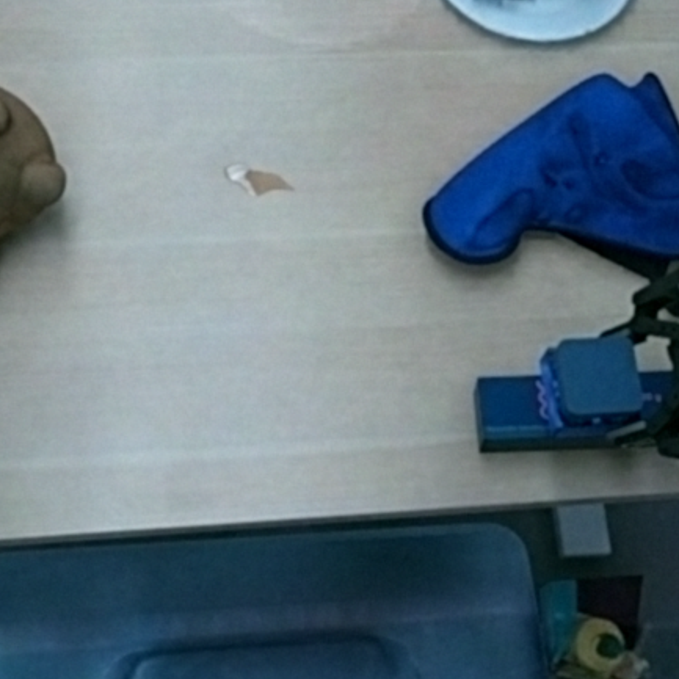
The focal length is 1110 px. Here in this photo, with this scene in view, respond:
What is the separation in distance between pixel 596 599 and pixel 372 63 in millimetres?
868

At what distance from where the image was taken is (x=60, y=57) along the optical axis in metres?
1.011

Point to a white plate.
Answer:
(563,10)

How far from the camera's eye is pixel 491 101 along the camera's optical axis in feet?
3.354

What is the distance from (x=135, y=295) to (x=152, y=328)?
33mm

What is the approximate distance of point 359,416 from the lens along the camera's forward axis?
90.9cm

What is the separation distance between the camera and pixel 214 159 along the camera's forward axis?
98.4cm

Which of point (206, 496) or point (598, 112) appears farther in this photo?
point (598, 112)

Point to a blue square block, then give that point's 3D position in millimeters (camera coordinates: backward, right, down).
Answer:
[584, 392], at (-818, 179, 39)

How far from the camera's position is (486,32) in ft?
3.441

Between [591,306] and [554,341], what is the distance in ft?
0.156

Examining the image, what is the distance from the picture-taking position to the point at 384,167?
991 millimetres

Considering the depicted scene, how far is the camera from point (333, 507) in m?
0.881

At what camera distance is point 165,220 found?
960 mm

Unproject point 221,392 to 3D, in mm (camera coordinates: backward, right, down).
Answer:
(-909, -96, 43)

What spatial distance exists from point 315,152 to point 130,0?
0.235 metres

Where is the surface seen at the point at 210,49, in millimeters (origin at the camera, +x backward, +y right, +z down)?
(-1024, -119, -269)
